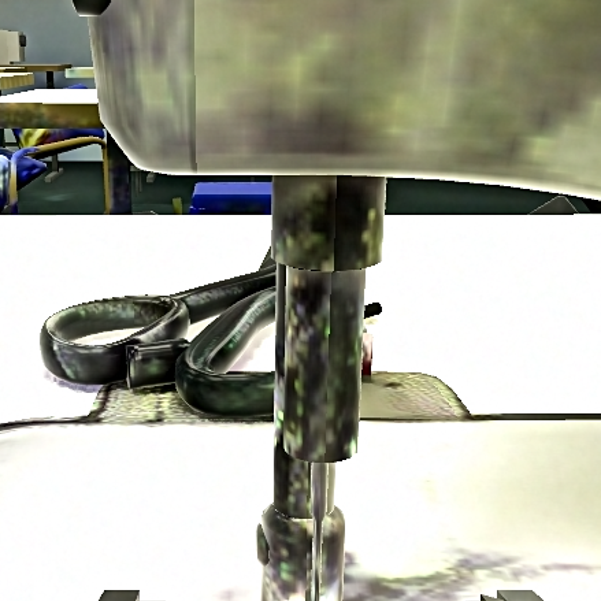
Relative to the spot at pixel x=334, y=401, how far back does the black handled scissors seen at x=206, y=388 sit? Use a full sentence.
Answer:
How much farther the black handled scissors seen at x=206, y=388 is than the spot at pixel x=334, y=401 from the camera: 106 millimeters.
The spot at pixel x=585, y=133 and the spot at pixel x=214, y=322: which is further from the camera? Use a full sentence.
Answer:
Checking the spot at pixel x=585, y=133 against the spot at pixel x=214, y=322, the farther from the camera turns out to be the spot at pixel x=214, y=322.
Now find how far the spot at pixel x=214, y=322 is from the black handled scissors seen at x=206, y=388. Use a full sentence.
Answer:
As the crow flies, the black handled scissors seen at x=206, y=388 to the spot at pixel x=214, y=322 is 40 millimeters.
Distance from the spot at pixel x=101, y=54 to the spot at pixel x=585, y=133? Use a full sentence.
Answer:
Going straight from the spot at pixel x=585, y=133 to the spot at pixel x=101, y=54 covers 37 millimeters.
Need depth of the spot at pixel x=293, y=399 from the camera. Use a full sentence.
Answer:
The spot at pixel x=293, y=399 lies at roughly 80 millimeters from the camera.
